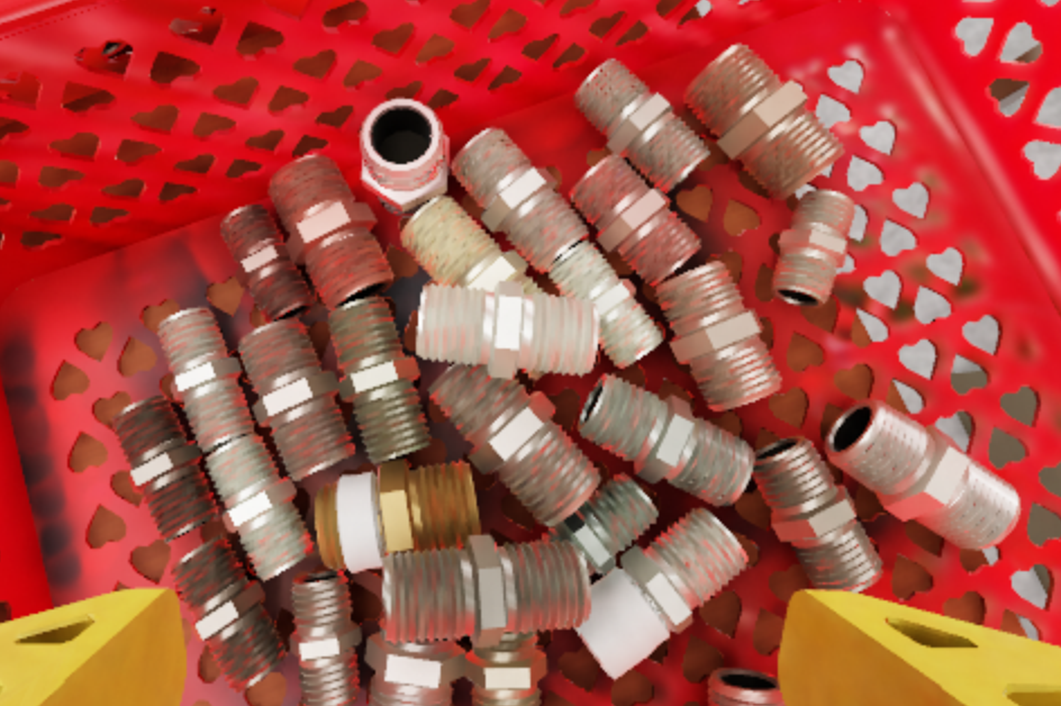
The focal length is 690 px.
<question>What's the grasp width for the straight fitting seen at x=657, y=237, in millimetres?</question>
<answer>22 millimetres</answer>
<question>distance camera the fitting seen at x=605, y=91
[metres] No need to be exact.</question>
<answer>0.20 metres</answer>
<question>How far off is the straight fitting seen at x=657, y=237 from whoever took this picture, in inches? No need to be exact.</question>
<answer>7 inches</answer>
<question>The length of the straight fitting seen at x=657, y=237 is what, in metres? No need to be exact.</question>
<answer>0.04 metres</answer>
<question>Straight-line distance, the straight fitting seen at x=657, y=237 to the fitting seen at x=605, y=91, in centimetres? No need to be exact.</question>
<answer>5 centimetres</answer>
